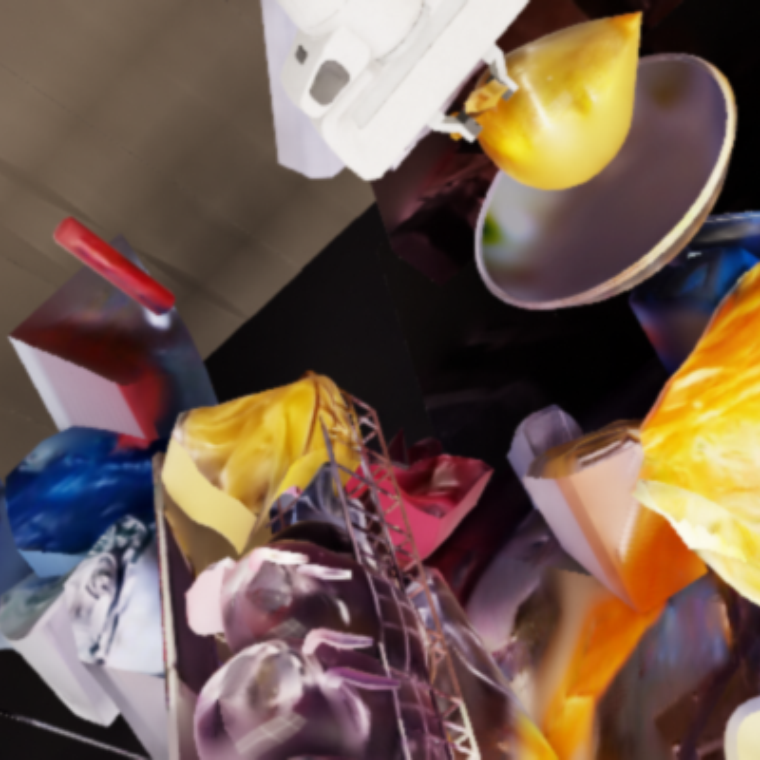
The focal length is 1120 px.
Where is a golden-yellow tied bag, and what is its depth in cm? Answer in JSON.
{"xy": [582, 69], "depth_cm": 87.3}
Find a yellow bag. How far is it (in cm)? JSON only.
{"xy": [225, 453], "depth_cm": 105.5}
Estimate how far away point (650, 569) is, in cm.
112.9
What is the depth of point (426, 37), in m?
0.811
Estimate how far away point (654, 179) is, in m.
1.002
